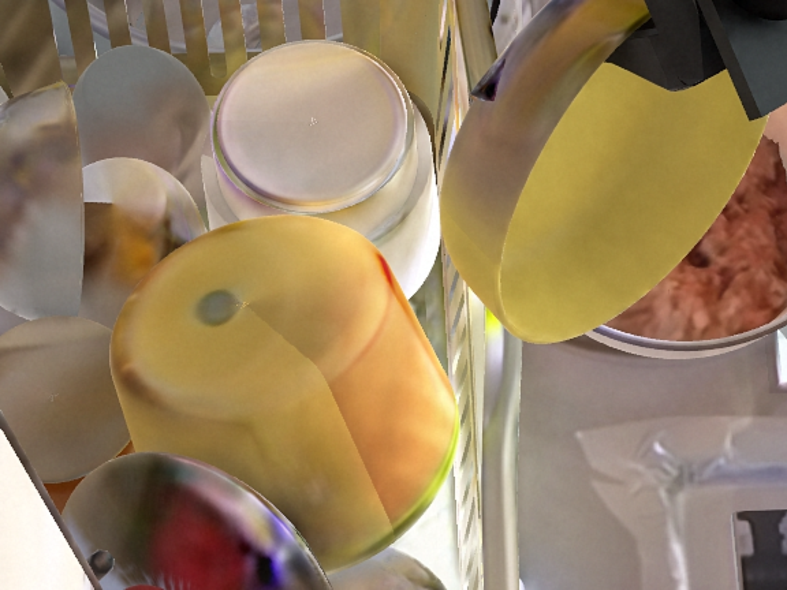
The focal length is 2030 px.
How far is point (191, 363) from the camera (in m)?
0.865
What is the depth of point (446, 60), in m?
1.007
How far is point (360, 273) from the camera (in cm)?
88.5
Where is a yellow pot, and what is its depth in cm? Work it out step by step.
Position in the image: (239, 392)
Edges: (145, 276), (449, 471)
Size in the image = √((449 - 145)² + (471 - 276)²) = 361 px
True size ≈ 16.3 cm
Depth = focal length · true size / size in the image = 2030 · 16.3 / 361 = 91.7 cm
